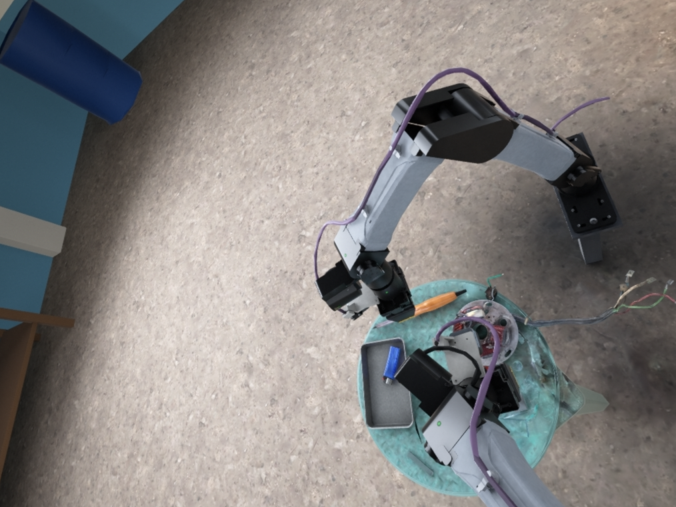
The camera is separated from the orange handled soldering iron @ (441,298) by 32.6 inches.
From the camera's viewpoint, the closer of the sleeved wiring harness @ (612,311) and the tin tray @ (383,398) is the sleeved wiring harness.
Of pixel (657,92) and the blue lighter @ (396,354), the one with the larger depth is pixel (657,92).
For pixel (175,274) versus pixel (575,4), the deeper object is pixel (175,274).
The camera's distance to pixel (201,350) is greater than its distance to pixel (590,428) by 37.8 inches.
